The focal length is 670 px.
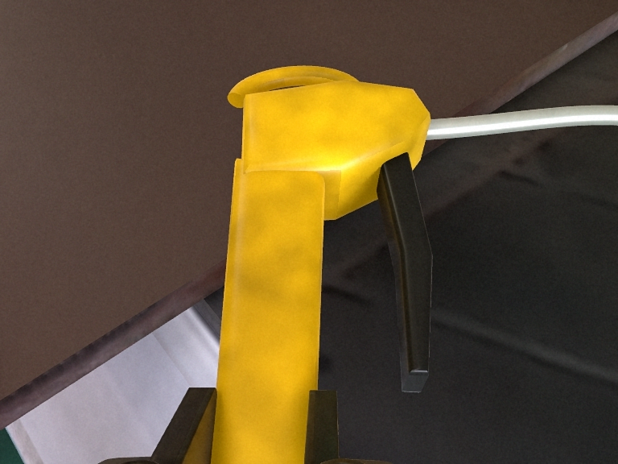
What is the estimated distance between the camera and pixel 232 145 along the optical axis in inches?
11.98

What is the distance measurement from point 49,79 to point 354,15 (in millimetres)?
162

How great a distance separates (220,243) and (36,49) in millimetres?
159

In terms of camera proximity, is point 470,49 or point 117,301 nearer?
point 117,301

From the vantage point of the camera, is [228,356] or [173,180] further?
[173,180]

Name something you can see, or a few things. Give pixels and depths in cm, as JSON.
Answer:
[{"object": "yellow air blow gun", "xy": [267, 333], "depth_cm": 16.7}]

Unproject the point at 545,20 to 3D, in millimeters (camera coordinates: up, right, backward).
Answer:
(115, 129, -363)

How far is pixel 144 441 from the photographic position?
0.31 metres

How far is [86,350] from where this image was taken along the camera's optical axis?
0.806 feet

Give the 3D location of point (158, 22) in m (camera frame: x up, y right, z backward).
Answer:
(0.112, -0.081, -0.356)

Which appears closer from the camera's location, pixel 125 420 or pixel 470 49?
pixel 125 420

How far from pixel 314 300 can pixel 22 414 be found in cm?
13.7

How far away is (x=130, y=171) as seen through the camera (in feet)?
0.96

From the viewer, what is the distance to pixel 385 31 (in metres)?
0.35

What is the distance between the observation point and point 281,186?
0.635ft

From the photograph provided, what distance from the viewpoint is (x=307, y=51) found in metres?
0.34

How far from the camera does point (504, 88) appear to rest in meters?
0.34

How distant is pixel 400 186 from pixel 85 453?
0.780ft
